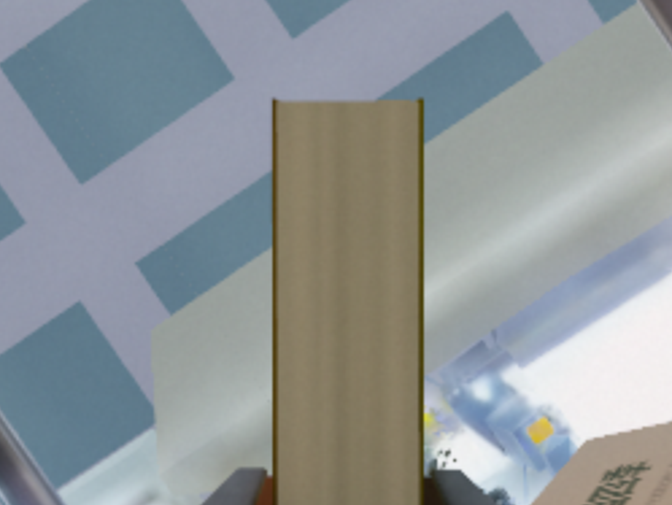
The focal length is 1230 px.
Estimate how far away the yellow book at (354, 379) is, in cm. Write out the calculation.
Real size ≈ 1.7 cm
Edge pixels: (273, 379), (423, 379)
Size in the image = 423 - 273 = 150 px
Depth = focal length × real size / size in the image = 1230 × 1.7 / 150 = 13.9 cm
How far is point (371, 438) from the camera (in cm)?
14.2
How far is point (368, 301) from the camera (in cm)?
14.2
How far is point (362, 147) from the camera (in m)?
0.142
